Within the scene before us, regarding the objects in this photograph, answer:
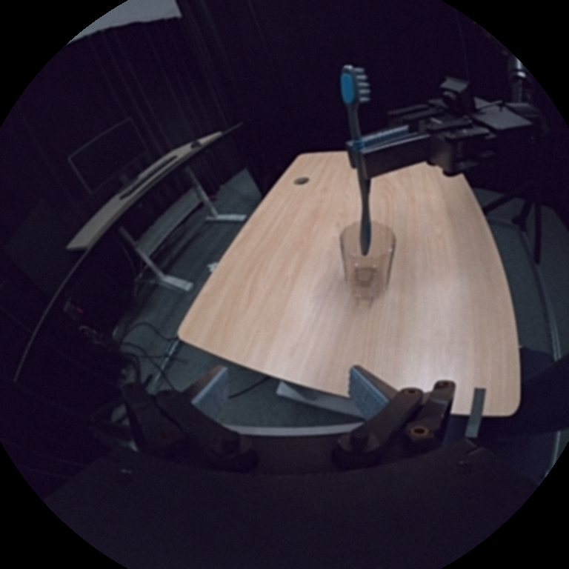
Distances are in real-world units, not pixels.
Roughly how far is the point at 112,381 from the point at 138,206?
1.076 m

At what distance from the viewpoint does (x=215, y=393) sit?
0.114m

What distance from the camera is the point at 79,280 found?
3.694 feet

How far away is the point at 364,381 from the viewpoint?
11.5 centimetres

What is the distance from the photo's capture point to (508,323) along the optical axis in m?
0.224

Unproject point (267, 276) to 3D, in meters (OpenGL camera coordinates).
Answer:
(-0.031, 0.015, -0.422)

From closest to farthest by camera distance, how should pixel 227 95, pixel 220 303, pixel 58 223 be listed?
pixel 220 303 < pixel 58 223 < pixel 227 95

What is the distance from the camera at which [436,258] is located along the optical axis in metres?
0.340

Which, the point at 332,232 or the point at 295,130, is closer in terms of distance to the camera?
the point at 332,232

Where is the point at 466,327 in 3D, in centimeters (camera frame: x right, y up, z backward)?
(27.2, -6.4, -25.3)

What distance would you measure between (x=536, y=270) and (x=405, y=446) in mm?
1645

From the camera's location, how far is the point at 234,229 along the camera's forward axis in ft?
5.768

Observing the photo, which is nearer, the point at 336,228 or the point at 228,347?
the point at 228,347

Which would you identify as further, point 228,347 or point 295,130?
point 295,130

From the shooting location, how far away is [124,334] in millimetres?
1359

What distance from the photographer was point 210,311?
0.407m

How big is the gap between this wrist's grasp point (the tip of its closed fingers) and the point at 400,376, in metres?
0.182

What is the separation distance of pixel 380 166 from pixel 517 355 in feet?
1.127

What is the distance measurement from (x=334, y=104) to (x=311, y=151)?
0.471 meters

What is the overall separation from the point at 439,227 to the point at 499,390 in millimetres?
335

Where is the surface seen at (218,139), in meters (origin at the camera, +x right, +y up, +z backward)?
(-0.416, 0.920, -1.174)

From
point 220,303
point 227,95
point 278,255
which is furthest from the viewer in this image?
point 227,95

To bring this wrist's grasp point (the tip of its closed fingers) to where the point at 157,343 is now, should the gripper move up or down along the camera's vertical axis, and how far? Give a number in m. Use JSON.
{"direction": "down", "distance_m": 0.302}

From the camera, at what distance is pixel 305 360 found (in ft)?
0.994

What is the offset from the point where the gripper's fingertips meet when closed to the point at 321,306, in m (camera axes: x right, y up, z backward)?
(0.055, 0.035, -0.193)

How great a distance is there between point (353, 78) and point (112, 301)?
188.9 cm

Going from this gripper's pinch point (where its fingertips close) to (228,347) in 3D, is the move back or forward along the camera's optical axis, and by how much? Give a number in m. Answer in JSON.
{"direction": "forward", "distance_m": 0.190}
